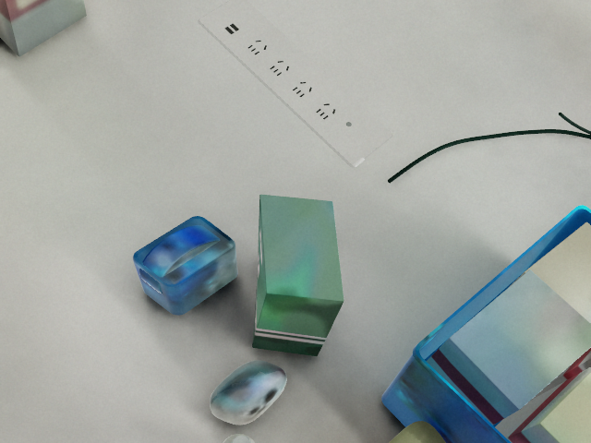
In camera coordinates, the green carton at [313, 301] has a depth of 0.68 m.
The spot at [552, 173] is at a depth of 0.95 m.
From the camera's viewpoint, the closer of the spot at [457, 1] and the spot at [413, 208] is the spot at [413, 208].
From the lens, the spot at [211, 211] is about 0.87 m away.
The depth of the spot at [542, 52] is 1.03 m.
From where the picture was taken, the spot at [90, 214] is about 0.85 m away.
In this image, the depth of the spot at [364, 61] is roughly 0.99 m.
